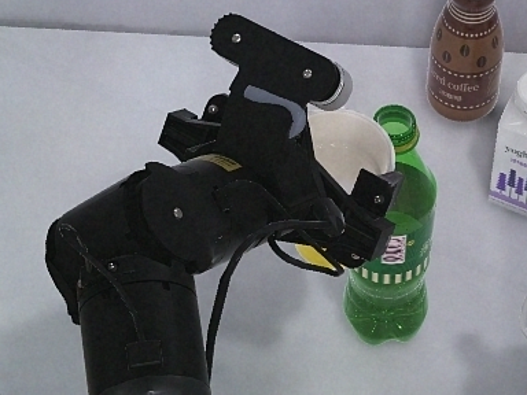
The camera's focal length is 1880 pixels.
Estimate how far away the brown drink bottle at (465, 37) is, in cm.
143.0
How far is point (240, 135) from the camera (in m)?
0.990
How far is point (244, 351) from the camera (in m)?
1.365
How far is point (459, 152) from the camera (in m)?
1.474
